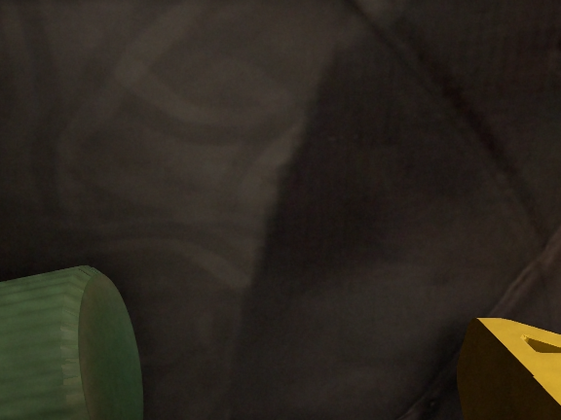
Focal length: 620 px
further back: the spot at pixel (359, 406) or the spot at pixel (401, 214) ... The spot at pixel (359, 406).
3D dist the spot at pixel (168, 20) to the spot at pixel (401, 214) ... 4.3 centimeters.
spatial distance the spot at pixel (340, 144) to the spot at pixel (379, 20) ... 1.7 centimeters.
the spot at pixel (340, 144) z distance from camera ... 8.3 centimeters.
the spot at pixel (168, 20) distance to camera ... 7.1 centimeters.
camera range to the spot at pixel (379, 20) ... 7.3 centimeters.
